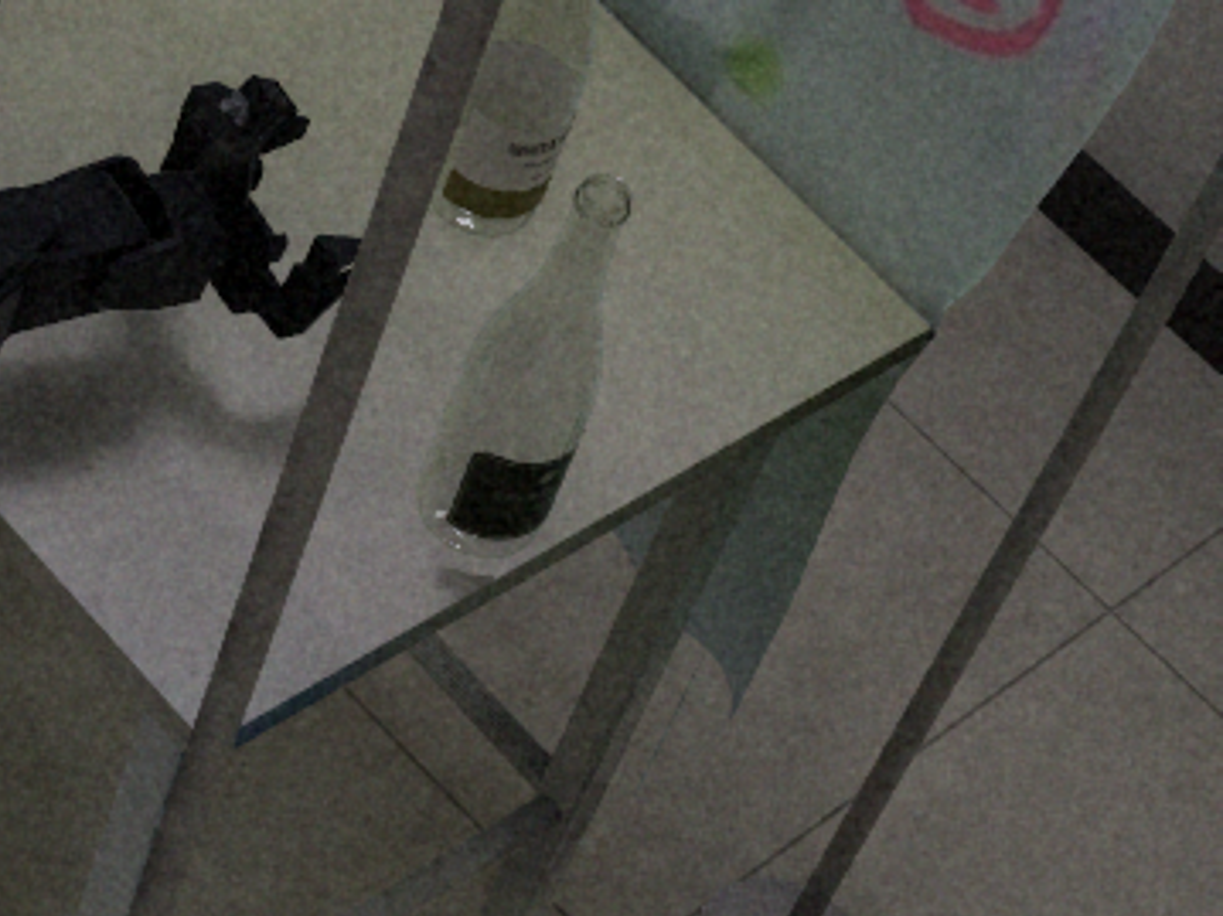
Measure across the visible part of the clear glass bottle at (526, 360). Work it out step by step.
Physical size ≈ 7.6 cm
Opposite edges: (473, 339), (598, 389)
Size in the image = √((598 - 473)² + (389 - 339)²) = 135 px
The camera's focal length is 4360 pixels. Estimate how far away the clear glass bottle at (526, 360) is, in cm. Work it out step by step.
Distance from the camera = focal length × physical size / size in the image = 4360 × 7.6 / 135 = 245.5 cm
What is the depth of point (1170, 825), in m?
3.502
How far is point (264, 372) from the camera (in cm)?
260.2
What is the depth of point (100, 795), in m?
3.290
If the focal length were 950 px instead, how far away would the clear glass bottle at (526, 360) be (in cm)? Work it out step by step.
Distance from the camera = focal length × physical size / size in the image = 950 × 7.6 / 135 = 53.5 cm
